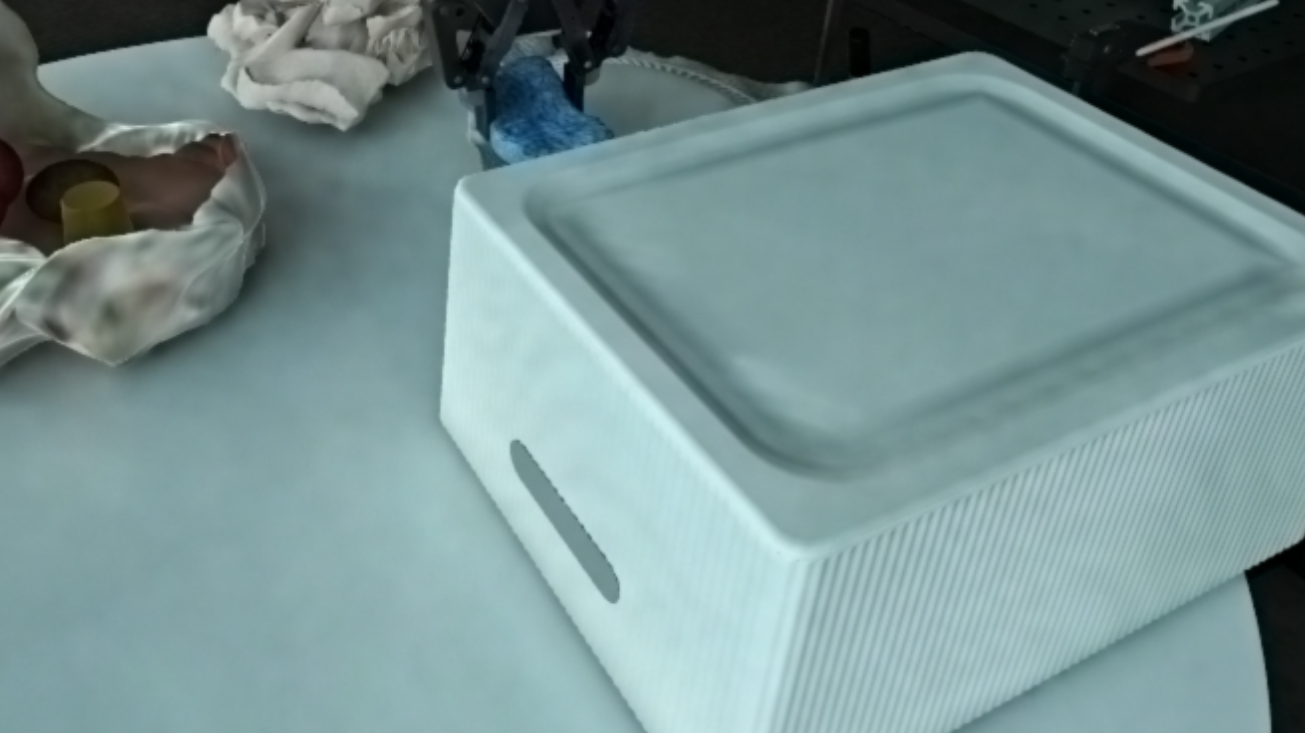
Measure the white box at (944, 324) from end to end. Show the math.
Physical span: about 38.9 cm
Opposite edges: (528, 553), (1221, 173)
Apparent span = sqrt((1221 - 528)^2 + (553 - 173)^2) = 790 px
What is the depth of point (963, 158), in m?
0.609
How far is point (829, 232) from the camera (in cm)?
55.1
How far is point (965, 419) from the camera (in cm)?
44.7
